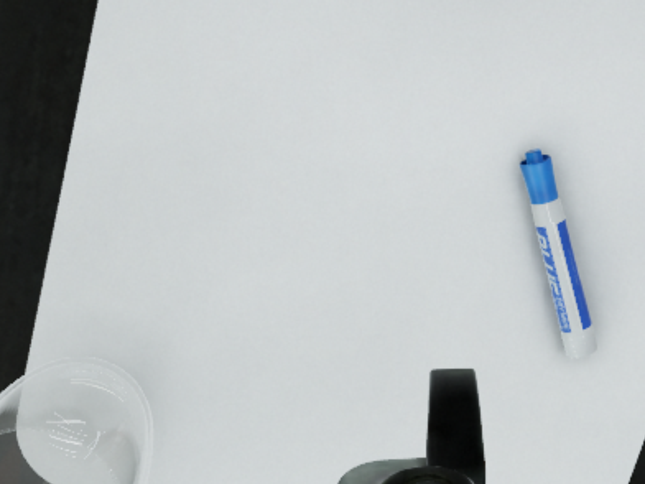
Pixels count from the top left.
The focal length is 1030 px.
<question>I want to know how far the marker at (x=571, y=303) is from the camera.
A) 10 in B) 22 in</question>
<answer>B) 22 in</answer>
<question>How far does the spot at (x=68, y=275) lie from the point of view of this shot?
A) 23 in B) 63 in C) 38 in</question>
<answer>A) 23 in</answer>
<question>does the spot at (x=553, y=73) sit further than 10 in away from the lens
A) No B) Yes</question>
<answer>B) Yes</answer>
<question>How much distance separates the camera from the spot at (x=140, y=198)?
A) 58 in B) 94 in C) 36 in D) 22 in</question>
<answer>D) 22 in</answer>
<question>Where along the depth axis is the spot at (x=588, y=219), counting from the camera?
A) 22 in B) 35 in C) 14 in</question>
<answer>A) 22 in</answer>
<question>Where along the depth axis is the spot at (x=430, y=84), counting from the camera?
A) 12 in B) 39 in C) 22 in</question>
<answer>C) 22 in</answer>
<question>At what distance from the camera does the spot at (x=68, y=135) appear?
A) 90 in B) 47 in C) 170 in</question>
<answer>B) 47 in</answer>
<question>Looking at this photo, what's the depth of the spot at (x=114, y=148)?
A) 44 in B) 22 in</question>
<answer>B) 22 in</answer>
